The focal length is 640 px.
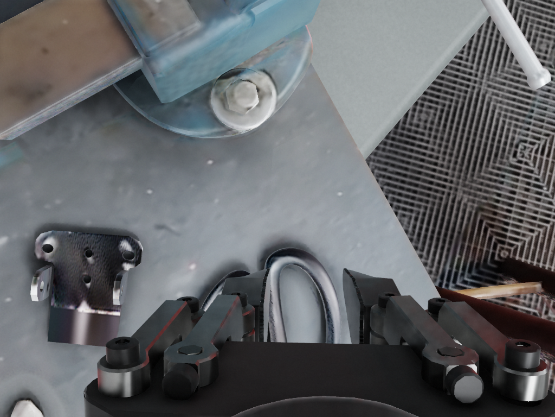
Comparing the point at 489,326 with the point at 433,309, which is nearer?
the point at 489,326

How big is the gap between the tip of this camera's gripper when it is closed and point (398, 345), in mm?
94

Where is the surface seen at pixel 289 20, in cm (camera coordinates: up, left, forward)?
(8.6, -0.5, 29.3)

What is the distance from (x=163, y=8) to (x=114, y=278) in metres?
0.128

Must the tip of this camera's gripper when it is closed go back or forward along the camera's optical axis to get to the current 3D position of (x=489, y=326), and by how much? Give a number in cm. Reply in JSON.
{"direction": "back", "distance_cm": 9.9}

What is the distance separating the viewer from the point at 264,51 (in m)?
0.314

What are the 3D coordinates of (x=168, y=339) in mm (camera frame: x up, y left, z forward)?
(-29, 24, 144)

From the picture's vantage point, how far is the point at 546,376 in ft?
0.393

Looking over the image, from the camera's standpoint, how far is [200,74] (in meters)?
0.289

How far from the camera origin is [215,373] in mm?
128

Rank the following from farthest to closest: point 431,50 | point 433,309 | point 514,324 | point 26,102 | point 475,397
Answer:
point 431,50
point 514,324
point 26,102
point 433,309
point 475,397

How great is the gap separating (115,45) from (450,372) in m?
0.194

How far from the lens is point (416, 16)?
1010 millimetres

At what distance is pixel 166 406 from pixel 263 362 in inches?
1.03

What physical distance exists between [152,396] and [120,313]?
192 millimetres

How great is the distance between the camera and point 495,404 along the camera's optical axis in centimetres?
12.1

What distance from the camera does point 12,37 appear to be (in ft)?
0.834

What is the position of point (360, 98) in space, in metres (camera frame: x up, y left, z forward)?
(0.171, -0.129, 0.994)

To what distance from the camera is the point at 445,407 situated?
4.73 inches

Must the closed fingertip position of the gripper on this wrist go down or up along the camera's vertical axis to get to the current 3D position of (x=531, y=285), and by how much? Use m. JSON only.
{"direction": "down", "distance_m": 0.103}

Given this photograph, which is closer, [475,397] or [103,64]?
[475,397]

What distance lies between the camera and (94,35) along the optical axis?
0.258m

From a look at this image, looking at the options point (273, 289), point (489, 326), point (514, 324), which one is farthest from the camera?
point (514, 324)

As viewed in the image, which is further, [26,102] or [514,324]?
[514,324]

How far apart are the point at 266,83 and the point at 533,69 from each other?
0.131 m

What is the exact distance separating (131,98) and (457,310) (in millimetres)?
208

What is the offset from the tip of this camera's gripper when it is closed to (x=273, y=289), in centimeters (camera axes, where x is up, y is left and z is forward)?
(-1.3, 1.3, 6.6)
